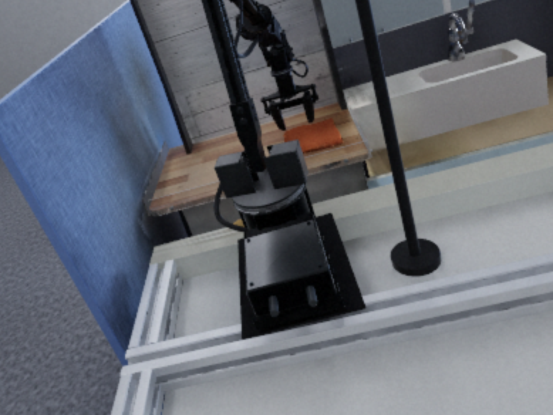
1. How far does the camera sit from the orange cloth at x=319, y=131?
Options: 94.0 centimetres | 28.5 centimetres | 51.8 centimetres
94.0 centimetres
2. How far from the surface at x=528, y=370 is the surface at x=182, y=375?
Options: 17.9 centimetres | 35.4 centimetres
35.4 centimetres
3. In this photo, does the surface at x=415, y=395 lie less than 80 centimetres from the point the shot was taken from?
Options: Yes | No
Yes
